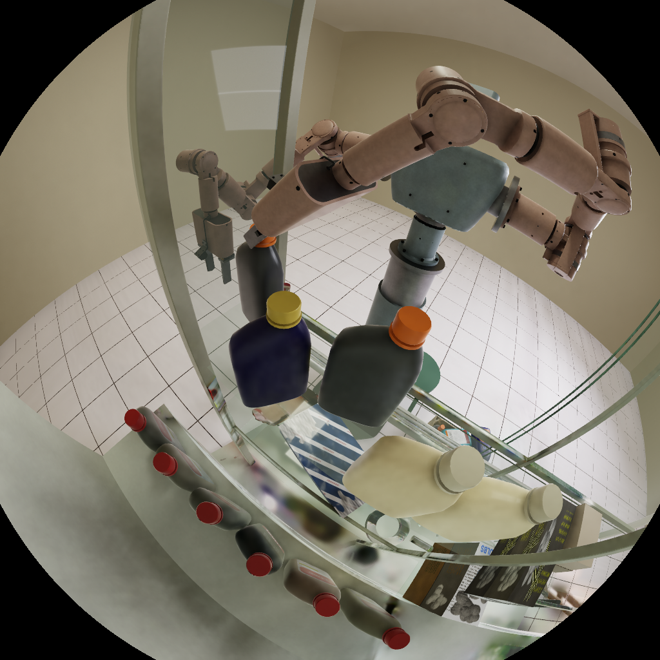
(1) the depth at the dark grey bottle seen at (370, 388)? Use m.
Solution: 0.343
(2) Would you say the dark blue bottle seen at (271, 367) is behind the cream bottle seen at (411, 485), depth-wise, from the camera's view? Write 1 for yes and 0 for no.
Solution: 1
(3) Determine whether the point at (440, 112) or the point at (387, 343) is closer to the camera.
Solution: point at (440, 112)
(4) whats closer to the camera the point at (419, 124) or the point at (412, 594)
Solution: point at (419, 124)
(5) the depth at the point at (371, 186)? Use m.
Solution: 0.294
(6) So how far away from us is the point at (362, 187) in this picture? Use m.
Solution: 0.279
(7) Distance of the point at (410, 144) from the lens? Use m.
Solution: 0.179
